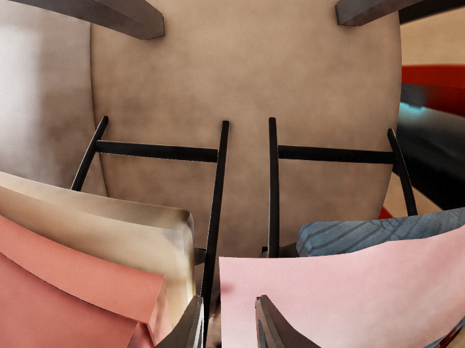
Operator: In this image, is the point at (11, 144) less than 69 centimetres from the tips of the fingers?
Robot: yes
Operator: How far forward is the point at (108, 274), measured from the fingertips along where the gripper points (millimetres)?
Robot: approximately 7 millimetres
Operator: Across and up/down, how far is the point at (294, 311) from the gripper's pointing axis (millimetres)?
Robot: right by 44 millimetres / down by 26 millimetres
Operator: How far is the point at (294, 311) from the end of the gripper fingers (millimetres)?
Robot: approximately 52 millimetres
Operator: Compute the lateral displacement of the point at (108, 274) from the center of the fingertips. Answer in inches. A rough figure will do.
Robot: left by 3 inches
